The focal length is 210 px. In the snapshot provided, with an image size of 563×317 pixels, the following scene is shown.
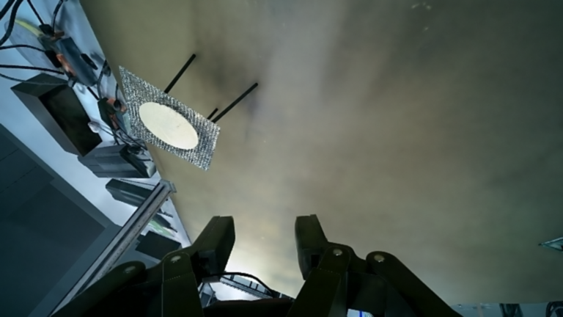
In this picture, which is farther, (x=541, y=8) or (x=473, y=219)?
(x=473, y=219)

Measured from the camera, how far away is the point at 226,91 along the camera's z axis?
38.4cm

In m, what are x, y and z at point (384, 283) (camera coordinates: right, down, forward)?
(0.045, 0.055, 0.094)

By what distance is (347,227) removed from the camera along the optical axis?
609 millimetres

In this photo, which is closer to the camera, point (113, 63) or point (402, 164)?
point (402, 164)

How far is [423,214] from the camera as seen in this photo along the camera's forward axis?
18.44 inches

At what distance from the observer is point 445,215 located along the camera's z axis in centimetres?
44.9

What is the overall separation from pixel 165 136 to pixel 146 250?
149.8 cm

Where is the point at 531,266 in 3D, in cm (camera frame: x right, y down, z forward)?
(56.9, 24.6, 48.8)

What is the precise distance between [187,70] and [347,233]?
23.07 inches

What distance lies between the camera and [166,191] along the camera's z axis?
0.75 m

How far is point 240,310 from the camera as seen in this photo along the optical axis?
7.7cm

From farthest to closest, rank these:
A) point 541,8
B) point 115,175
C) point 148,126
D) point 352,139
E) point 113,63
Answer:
1. point 115,175
2. point 113,63
3. point 352,139
4. point 148,126
5. point 541,8

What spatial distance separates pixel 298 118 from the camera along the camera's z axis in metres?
0.38

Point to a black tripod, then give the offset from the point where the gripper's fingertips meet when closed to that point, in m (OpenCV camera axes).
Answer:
(252, 87), offset (-0.034, -0.166, 0.174)

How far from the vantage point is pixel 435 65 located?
259 millimetres

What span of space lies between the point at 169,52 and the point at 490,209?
25.21 inches

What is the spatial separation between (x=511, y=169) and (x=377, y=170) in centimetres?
18.8

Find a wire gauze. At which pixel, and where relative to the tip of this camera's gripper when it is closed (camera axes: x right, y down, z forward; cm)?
(177, 131), offset (-12.7, -8.9, 12.0)
